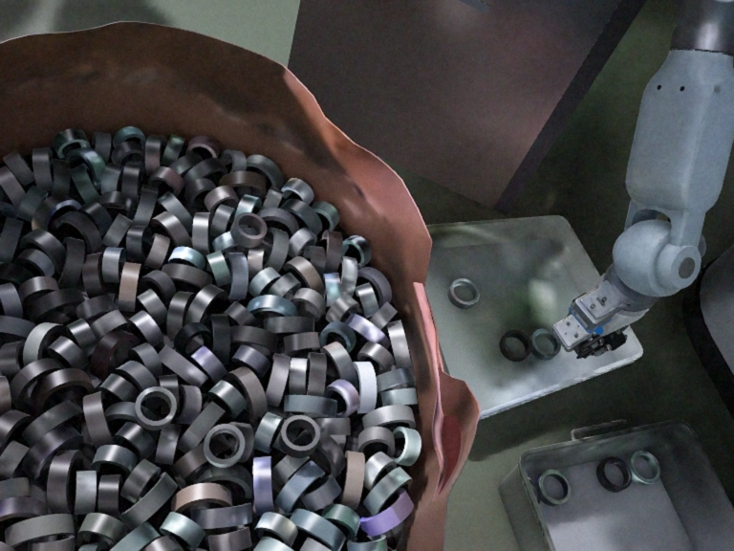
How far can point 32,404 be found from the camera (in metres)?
0.673

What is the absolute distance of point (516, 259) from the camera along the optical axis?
54.45 inches

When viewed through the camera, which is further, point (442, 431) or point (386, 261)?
point (386, 261)

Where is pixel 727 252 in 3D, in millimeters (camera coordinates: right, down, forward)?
(620, -40, 1291)

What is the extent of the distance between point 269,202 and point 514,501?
1.904 feet

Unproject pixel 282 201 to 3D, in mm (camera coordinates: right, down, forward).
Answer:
(-97, -85, 863)

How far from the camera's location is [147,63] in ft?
2.581

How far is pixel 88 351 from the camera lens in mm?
699

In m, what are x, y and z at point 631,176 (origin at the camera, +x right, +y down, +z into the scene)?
(0.326, -0.122, 0.927)

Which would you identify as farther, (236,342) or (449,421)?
(236,342)

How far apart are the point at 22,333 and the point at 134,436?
0.485ft

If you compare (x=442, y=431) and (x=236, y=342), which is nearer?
(x=442, y=431)

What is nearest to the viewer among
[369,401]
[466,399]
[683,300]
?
[466,399]

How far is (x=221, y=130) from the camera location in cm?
85.7

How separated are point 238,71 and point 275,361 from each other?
304 millimetres

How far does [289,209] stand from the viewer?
833mm

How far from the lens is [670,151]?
87.4 centimetres

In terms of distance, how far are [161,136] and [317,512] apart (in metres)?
0.444

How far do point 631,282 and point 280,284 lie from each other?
0.442 metres

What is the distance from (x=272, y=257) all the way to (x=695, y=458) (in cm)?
75.0

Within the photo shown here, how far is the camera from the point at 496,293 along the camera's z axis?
133.1cm

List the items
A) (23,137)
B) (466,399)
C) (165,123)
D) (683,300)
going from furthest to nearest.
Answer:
(683,300) → (165,123) → (23,137) → (466,399)

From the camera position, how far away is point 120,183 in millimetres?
824
